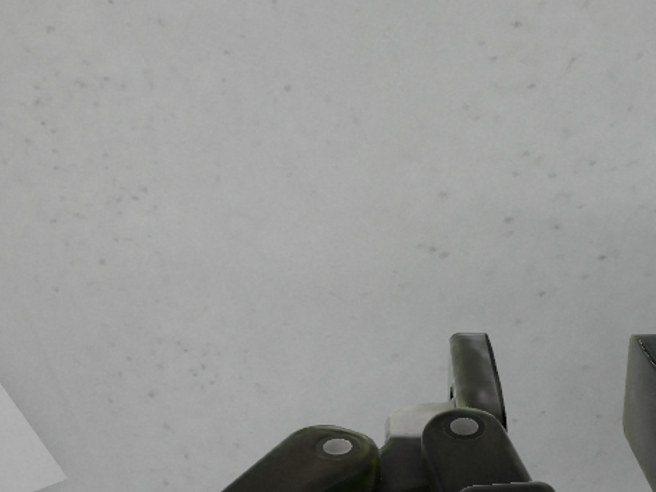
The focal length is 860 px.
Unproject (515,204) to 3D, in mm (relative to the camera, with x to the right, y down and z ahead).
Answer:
(61, -14, 279)

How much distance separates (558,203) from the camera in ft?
0.910

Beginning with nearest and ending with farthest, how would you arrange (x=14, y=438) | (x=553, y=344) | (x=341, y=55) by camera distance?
(x=341, y=55), (x=553, y=344), (x=14, y=438)

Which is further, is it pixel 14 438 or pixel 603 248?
pixel 14 438

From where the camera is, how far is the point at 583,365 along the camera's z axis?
0.985 feet

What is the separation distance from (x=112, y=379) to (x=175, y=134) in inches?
3.69

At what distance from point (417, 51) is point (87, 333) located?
148mm

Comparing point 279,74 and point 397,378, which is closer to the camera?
point 279,74

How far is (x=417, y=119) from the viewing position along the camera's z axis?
27.0 cm

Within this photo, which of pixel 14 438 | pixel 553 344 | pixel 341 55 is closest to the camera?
pixel 341 55

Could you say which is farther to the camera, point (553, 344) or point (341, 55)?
point (553, 344)

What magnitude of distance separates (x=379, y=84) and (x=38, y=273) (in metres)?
0.131

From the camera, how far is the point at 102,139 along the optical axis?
279mm

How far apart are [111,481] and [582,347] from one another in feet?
0.590

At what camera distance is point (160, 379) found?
312 mm

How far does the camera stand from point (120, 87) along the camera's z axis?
0.891ft

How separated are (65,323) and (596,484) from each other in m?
0.201

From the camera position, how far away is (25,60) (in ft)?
0.887

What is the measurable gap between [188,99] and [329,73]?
45 mm

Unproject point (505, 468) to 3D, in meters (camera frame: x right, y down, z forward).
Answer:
(0.023, 0.029, 0.112)

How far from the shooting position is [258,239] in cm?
28.9

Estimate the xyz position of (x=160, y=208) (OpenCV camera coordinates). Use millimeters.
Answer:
(-54, -12, 287)

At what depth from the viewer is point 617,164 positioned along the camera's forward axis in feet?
0.890
